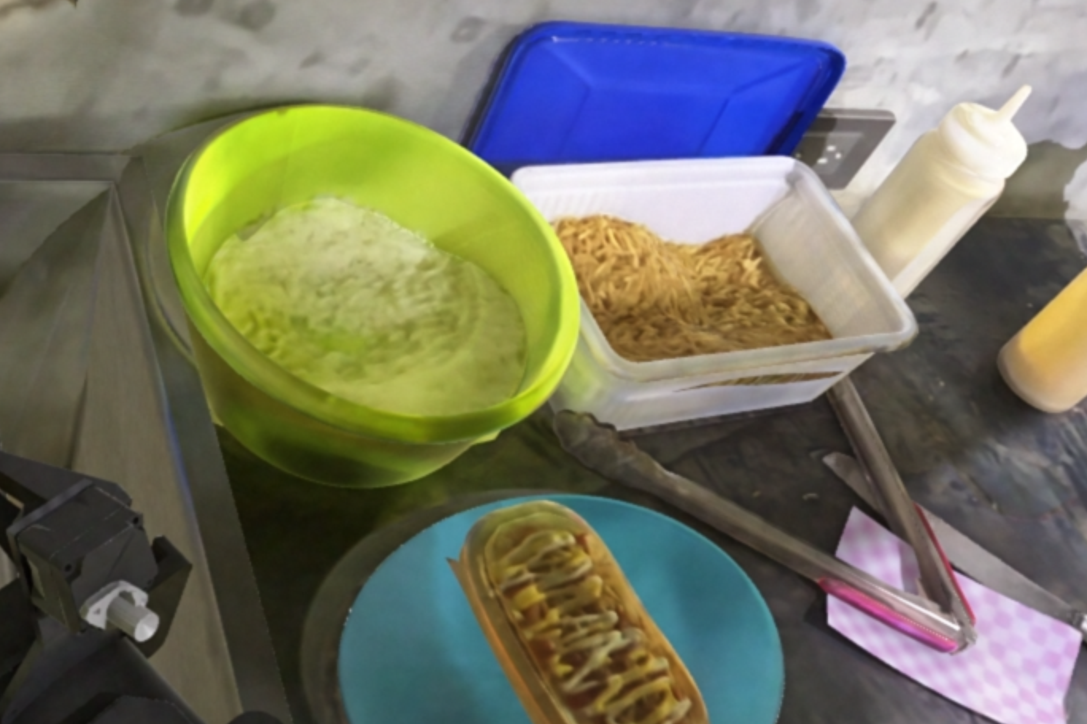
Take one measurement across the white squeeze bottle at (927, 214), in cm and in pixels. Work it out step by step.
True size ≈ 6.4 cm
Endpoints: (886, 176), (956, 241)
Size in the image = sqrt((956 - 886)^2 + (241 - 176)^2) = 96 px
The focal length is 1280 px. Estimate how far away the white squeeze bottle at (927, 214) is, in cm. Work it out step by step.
Distance = focal length * true size / size in the image = 1280 * 6.4 / 96 = 85.3 cm
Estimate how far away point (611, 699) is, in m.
0.66
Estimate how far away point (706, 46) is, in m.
0.85
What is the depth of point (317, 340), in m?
0.80
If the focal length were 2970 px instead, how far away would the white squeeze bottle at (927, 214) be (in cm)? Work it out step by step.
Distance = focal length * true size / size in the image = 2970 * 6.4 / 96 = 198.0 cm
